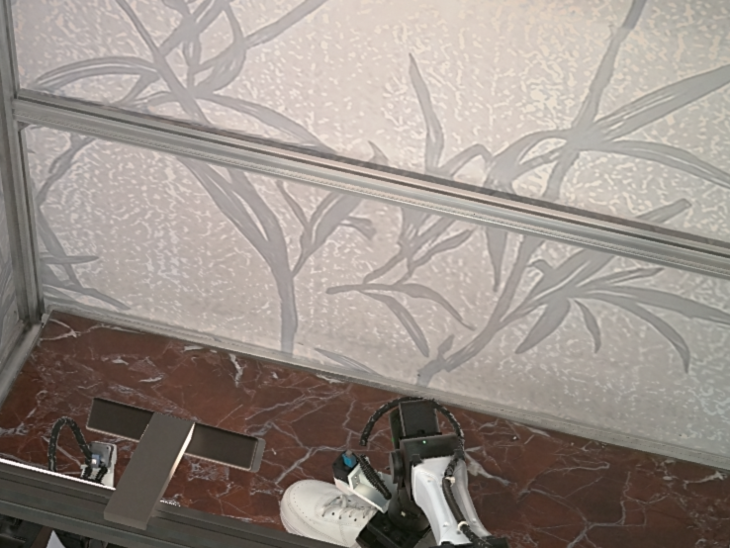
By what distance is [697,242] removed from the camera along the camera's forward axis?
10.690 feet

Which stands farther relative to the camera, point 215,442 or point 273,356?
point 273,356

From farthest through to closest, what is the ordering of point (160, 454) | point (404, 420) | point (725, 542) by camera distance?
point (725, 542) → point (404, 420) → point (160, 454)

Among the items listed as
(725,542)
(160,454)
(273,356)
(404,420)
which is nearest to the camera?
(160,454)

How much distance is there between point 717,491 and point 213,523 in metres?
1.373

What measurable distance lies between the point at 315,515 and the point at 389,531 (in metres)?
0.159

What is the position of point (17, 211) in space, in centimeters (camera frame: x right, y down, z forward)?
(-49.2, -8.9, 358.8)

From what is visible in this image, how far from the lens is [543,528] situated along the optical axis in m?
3.431

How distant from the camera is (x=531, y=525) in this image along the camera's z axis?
11.267 feet

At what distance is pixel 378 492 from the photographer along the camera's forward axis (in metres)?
3.199

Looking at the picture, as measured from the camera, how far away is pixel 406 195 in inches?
130.67

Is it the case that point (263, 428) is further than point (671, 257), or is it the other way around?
point (263, 428)

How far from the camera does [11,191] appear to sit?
11.732ft

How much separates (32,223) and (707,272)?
992 millimetres

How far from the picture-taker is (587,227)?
3.273m

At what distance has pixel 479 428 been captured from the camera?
11.661 feet

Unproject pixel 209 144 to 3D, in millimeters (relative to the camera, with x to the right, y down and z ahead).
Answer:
(-207, -172, 3372)

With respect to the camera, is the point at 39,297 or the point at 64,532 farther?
the point at 39,297

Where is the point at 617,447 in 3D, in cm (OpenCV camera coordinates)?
(35.2, 24.2, 353.3)

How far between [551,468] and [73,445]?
664mm

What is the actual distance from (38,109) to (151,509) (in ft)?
4.140

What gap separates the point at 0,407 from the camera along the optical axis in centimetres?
364.2

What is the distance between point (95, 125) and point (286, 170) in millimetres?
268
